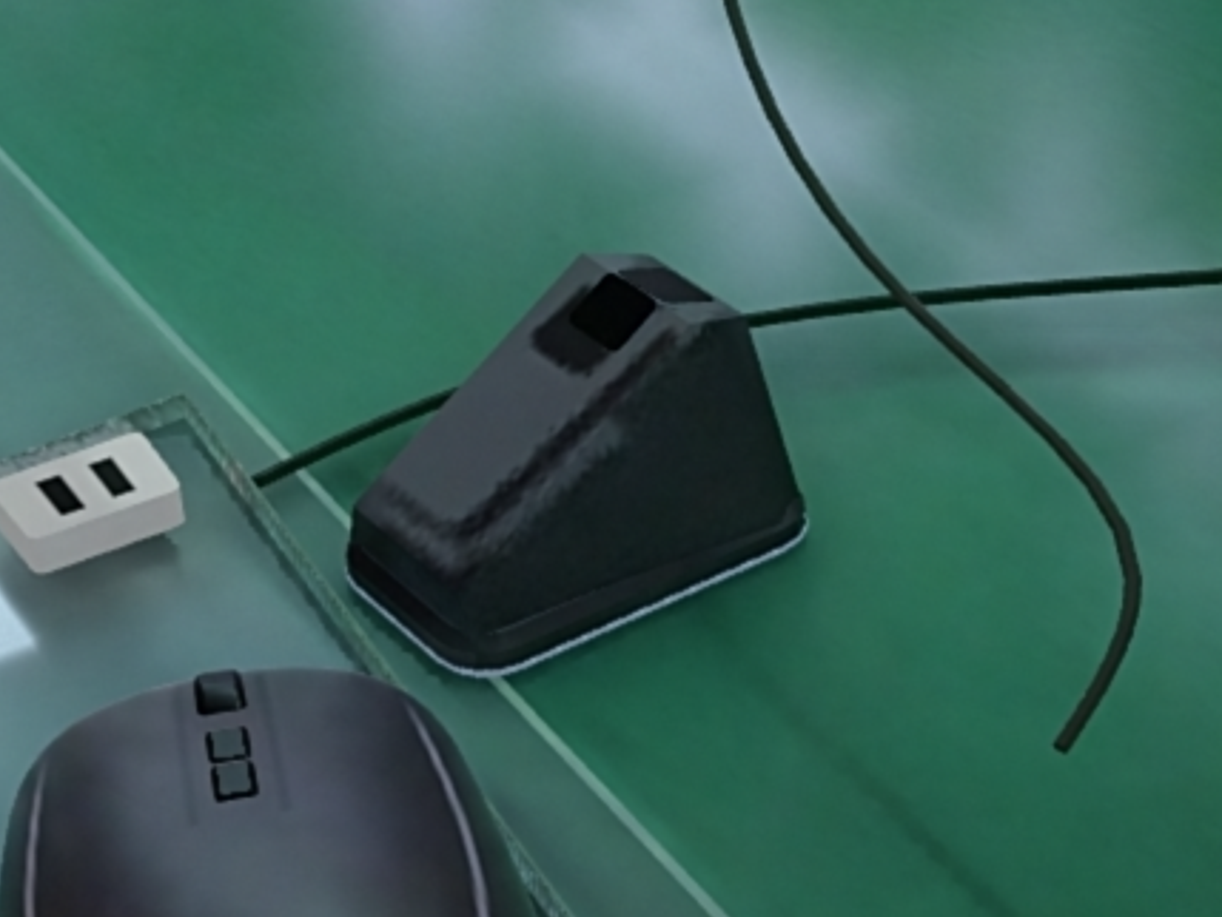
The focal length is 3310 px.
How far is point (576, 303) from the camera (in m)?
0.535
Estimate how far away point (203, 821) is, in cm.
42.4
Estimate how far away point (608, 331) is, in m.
0.527
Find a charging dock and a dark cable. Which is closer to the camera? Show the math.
Charging dock: pixel (522, 471), depth ≈ 52.0 cm
Dark cable: pixel (1043, 428), depth ≈ 44.2 cm
Depths: 44.2 < 52.0
Closer: dark cable
